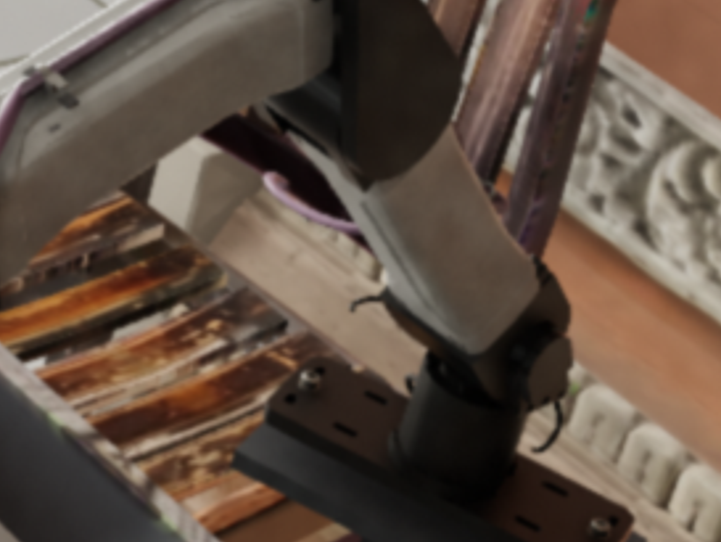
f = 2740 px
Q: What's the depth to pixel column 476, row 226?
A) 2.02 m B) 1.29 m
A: B
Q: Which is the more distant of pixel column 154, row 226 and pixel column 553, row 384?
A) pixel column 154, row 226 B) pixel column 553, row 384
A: A
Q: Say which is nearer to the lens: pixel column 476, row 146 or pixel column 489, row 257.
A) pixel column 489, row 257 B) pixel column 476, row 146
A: A
